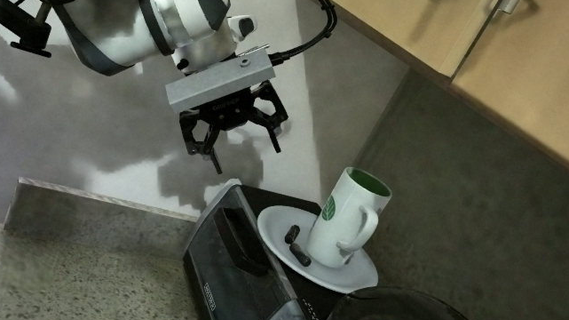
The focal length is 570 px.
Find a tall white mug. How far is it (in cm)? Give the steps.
Pixel: (366, 199)
Edges: (323, 264), (372, 176)
Span in pixels = √((372 - 323)² + (264 - 176)²) = 101 px
Physical span ≈ 16.5 cm
Distance = focal length × physical span / span in pixels = 570 × 16.5 / 101 = 93.1 cm
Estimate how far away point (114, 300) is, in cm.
95.5
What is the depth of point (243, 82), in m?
0.683
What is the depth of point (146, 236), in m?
1.074
